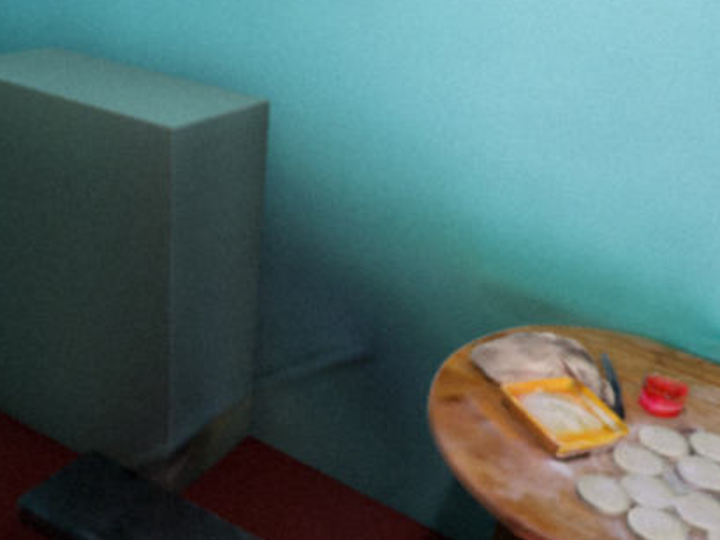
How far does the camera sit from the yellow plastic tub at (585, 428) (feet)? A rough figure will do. roughly 4 feet
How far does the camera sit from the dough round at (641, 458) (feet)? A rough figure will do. roughly 4 feet
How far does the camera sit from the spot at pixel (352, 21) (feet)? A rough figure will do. roughly 5 feet
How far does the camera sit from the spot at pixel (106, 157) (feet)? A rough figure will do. roughly 5 feet
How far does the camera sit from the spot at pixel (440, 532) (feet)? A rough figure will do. roughly 7 feet
